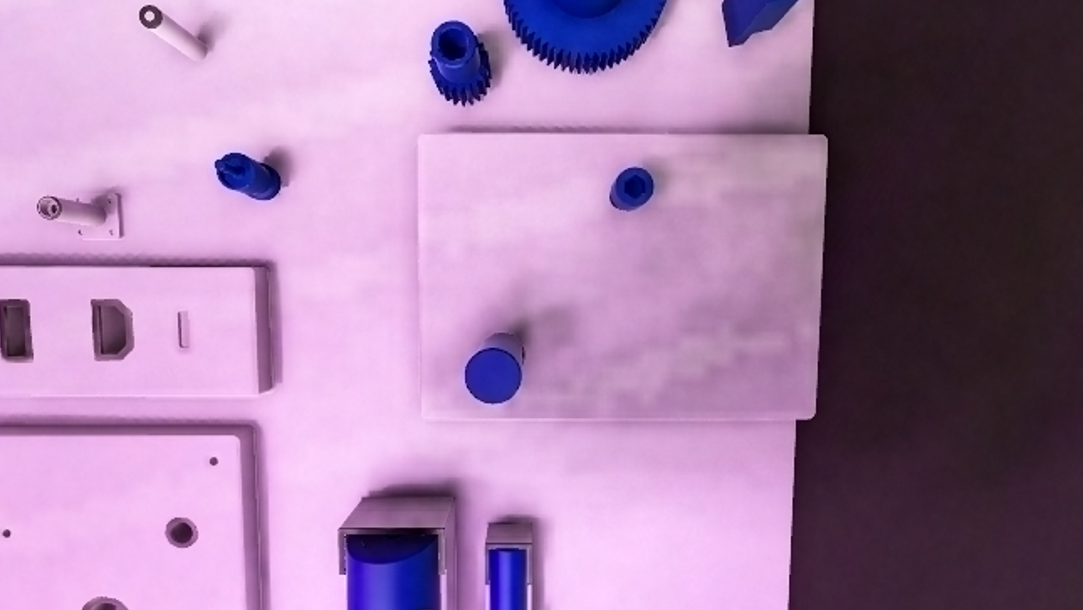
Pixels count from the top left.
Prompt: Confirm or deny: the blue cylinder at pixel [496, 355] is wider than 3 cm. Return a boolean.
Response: false

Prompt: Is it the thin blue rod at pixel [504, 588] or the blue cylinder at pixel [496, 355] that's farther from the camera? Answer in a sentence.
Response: Of the thin blue rod at pixel [504, 588] and the blue cylinder at pixel [496, 355], the one sitting further away is the thin blue rod.

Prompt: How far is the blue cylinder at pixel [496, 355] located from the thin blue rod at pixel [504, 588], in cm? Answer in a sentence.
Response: The distance separating the blue cylinder at pixel [496, 355] and the thin blue rod at pixel [504, 588] is roughly 10.2 cm.

